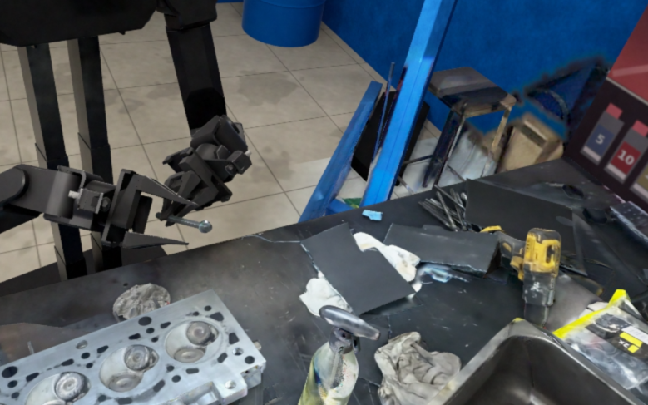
Tell me the distance from the camera to the point at column 593, row 221. 1.384 meters
Tell me the distance from the camera to the white cloth at column 396, row 255. 1.114 meters
Tell me the distance from the camera to the dark grey sandpaper sheet at column 383, row 284. 1.055 meters
Tell me the distance from the camera to the point at column 403, row 244. 1.178 meters
Tell me the distance from the camera to the point at column 24, row 232. 2.158 meters
Tell me the distance from the camera to the point at column 441, row 99. 2.162 meters
